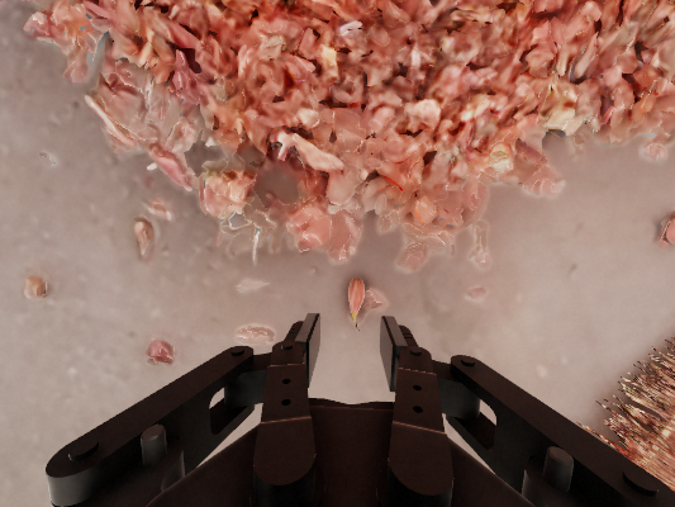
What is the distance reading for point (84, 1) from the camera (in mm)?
171

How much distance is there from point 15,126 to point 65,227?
0.253 feet

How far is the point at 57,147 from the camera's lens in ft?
0.644

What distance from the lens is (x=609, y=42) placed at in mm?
157

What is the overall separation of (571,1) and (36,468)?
523 millimetres

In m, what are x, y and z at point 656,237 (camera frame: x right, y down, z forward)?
(0.222, -0.011, 0.184)

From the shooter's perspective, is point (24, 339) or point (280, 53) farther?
point (24, 339)

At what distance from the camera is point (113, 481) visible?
6.2 cm

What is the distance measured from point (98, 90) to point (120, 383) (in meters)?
0.224

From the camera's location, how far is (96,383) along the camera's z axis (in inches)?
8.84

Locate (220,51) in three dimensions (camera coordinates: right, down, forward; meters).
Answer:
(-0.072, -0.125, 0.167)

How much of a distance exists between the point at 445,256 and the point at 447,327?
0.055 meters

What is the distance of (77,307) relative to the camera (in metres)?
0.215

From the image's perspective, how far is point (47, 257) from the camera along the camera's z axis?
210mm

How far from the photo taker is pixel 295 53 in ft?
0.544

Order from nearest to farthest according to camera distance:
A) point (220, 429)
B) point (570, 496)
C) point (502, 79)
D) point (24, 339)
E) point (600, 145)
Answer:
1. point (570, 496)
2. point (220, 429)
3. point (502, 79)
4. point (600, 145)
5. point (24, 339)

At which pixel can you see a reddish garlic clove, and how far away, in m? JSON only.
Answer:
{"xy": [359, 285], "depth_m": 0.190}

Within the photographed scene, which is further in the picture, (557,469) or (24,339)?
(24,339)
